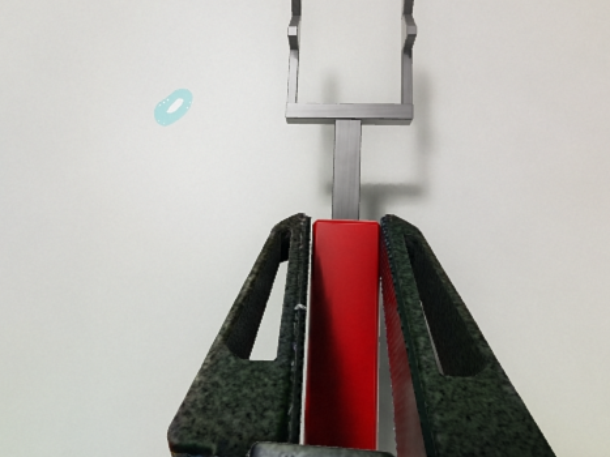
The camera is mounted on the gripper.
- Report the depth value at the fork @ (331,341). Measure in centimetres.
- 10.9cm
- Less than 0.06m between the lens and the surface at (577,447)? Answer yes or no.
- No
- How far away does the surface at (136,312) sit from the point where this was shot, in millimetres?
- 161mm
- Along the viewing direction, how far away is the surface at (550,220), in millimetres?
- 158mm
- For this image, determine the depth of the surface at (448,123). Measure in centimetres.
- 16.7cm
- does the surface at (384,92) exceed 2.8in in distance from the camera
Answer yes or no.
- Yes
